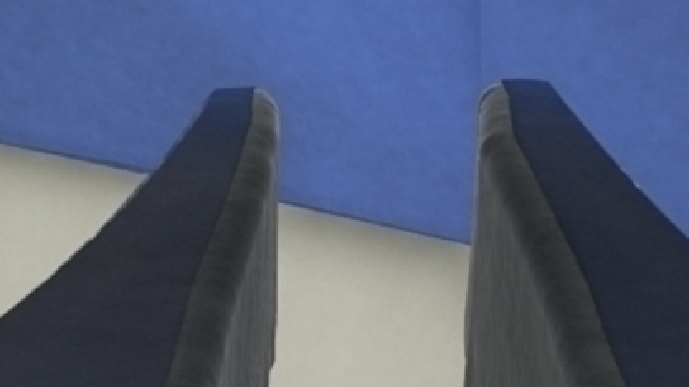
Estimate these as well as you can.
pixel (332, 128) lateral offset from jaws ... left by 6 millimetres
pixel (618, 52) L/R of the gripper ... right
pixel (75, 0) horizontal side vs hand ... left
forward fingertip travel left to pixel (332, 128) ... 93 millimetres
